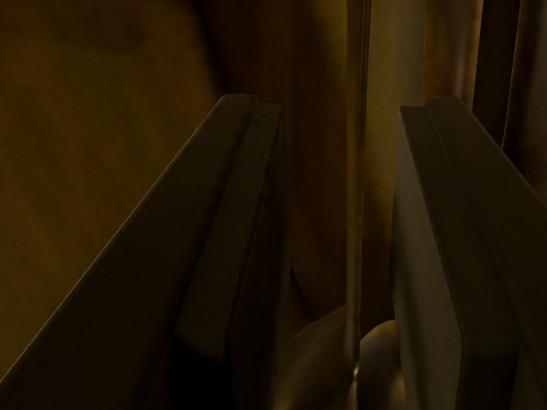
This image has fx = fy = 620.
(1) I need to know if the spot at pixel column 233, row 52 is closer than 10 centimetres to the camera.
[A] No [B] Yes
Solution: [A]
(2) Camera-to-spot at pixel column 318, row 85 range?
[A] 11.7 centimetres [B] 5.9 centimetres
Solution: [A]
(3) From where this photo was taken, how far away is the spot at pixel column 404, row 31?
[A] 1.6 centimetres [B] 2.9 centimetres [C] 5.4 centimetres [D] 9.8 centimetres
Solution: [D]
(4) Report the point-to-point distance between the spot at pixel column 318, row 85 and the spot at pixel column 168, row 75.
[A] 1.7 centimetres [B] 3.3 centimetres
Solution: [B]
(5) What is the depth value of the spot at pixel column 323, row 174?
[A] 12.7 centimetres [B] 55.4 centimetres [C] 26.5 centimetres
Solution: [A]
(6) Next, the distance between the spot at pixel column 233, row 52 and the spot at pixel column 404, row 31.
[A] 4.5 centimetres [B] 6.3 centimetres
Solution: [A]
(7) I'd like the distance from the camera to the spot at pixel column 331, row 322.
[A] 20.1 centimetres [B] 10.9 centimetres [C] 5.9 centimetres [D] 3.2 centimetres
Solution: [B]
